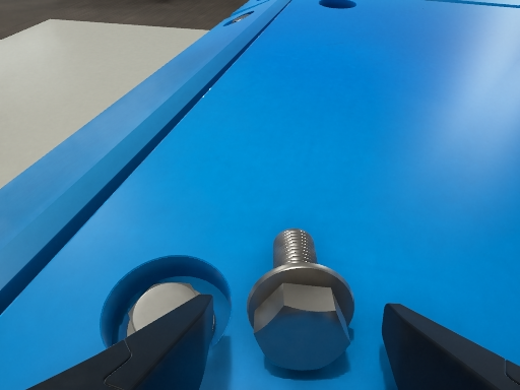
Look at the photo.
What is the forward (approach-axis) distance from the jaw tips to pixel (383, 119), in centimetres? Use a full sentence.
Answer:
Moving straight along its axis, the tool tip reaches the level of pixel (383, 119) after 14cm.
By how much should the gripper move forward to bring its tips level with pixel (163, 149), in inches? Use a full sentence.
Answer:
Along where the gripper points, the separation between its tips and pixel (163, 149) is 4in.
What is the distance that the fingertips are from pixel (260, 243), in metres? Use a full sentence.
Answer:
Right now, pixel (260, 243) is 0.05m from the gripper tips.
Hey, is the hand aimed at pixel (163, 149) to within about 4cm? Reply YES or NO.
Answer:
NO
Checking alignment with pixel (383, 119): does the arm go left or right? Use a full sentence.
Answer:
To line up with pixel (383, 119), the gripper must shift right.
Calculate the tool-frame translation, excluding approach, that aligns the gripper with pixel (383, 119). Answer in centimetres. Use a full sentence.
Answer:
The in-plane displacement from the gripper axis to pixel (383, 119) amounts to 6cm right and 6cm up.
